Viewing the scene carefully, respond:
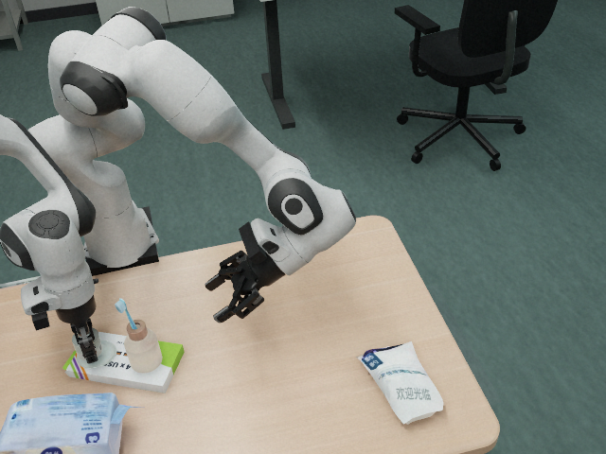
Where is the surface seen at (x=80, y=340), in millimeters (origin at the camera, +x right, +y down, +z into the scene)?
(-425, 218, 1278)

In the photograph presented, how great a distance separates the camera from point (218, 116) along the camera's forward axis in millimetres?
1129

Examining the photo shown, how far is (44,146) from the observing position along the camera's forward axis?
4.509 feet

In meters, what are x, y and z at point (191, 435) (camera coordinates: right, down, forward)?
(-0.210, 0.395, 1.267)

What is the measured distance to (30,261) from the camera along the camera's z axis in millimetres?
1206

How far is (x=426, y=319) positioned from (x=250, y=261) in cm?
43.3

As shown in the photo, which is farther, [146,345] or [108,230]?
[108,230]

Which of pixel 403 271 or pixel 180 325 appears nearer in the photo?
pixel 180 325

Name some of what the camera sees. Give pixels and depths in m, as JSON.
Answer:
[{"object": "white pouch", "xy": [416, 388], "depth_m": 1.282}, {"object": "frosted bottle", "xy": [137, 357], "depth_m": 1.319}]

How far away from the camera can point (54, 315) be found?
1.52 metres

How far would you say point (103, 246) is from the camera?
1.59 m

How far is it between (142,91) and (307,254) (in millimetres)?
420

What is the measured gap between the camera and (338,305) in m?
1.51

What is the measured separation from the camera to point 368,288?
1542 mm

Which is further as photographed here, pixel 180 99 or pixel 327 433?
pixel 327 433

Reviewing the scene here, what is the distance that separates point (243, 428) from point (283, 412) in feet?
0.27

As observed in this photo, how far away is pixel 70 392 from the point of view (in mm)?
1356

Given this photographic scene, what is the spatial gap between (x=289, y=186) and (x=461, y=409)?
540 millimetres
